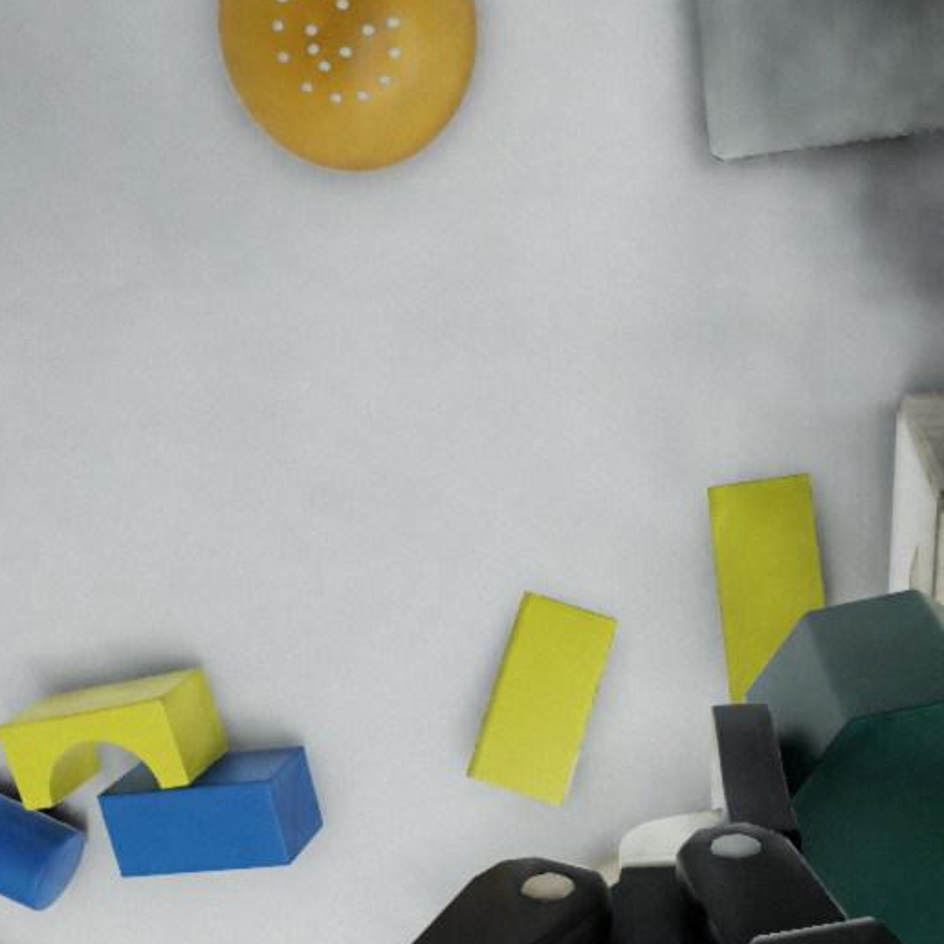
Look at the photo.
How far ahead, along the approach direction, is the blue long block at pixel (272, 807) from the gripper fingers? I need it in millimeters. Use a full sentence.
Along where the gripper points, the separation between its tips and the blue long block at pixel (272, 807) is 202 millimeters.
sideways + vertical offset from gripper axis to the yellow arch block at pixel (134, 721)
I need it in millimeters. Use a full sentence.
To center the yellow arch block at pixel (134, 721) on the tool axis, the gripper moves 190 millimeters left and 86 millimeters down.
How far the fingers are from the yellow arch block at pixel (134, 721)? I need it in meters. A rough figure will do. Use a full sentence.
The gap from the gripper tips to the yellow arch block at pixel (134, 721) is around 0.30 meters.
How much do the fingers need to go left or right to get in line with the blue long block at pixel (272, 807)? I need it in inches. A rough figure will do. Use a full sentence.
Laterally, the blue long block at pixel (272, 807) lies away from the gripper tips by 6 inches left.
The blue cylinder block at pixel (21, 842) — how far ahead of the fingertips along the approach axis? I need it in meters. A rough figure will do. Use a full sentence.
Moving straight along its axis, the tool tip reaches the level of the blue cylinder block at pixel (21, 842) after 0.22 meters.
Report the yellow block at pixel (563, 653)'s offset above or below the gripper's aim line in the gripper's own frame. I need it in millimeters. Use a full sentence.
The up/down offset of the yellow block at pixel (563, 653) from the tool axis, in the gripper's frame, is 64 millimeters down.
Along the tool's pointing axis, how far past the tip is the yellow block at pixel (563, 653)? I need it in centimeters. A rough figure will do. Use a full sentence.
The axial distance from the jaws to the yellow block at pixel (563, 653) is 21 centimeters.
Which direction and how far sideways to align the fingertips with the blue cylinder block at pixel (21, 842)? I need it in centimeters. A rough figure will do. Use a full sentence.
To line the gripper up with the blue cylinder block at pixel (21, 842), it needs to move 24 centimeters left.
